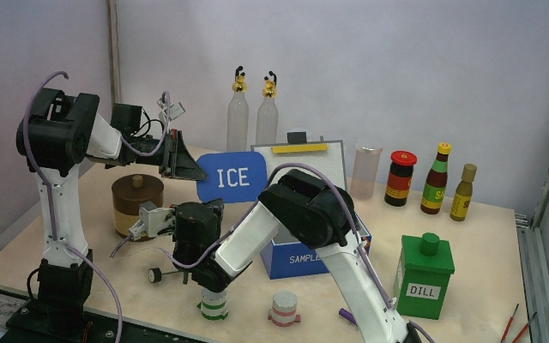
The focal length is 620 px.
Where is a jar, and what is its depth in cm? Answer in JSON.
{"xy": [398, 187], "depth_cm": 157.9}
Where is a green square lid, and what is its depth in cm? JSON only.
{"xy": [424, 257], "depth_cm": 120.5}
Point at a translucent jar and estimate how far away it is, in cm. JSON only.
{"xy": [366, 170], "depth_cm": 157.8}
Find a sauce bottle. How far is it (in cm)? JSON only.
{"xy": [440, 175], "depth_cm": 153.3}
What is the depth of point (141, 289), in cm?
126.3
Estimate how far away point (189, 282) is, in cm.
129.3
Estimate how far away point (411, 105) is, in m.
1.620
